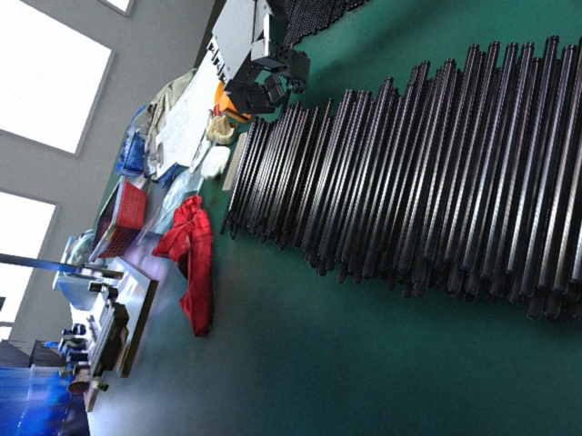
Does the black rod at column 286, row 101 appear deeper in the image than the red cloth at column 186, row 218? No
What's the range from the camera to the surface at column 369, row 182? The range from the camera to the surface at column 369, row 182 is 27.6 cm.
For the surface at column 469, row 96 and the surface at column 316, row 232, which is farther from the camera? Measured from the camera, the farther of the surface at column 469, row 96 and the surface at column 316, row 232 is the surface at column 316, row 232.
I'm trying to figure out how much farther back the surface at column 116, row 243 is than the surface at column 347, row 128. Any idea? Depth-wise, the surface at column 116, row 243 exceeds the surface at column 347, row 128 by 84.0 cm.
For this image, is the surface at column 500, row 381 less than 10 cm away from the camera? No
